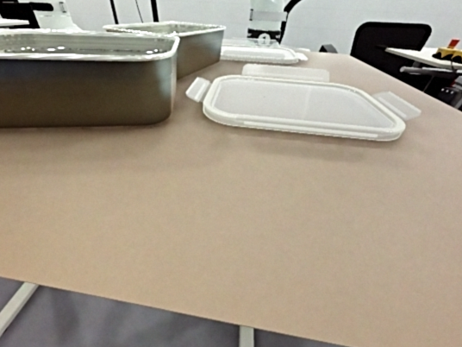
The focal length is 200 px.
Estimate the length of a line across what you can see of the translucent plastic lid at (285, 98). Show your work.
Actual size ≈ 23.3 cm
Edges: (188, 88), (421, 112)
Apparent size = √((421 − 188)² + (112 − 88)²) = 234 px
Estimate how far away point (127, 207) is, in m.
0.11
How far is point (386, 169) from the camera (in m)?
0.14
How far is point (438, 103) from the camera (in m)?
0.26
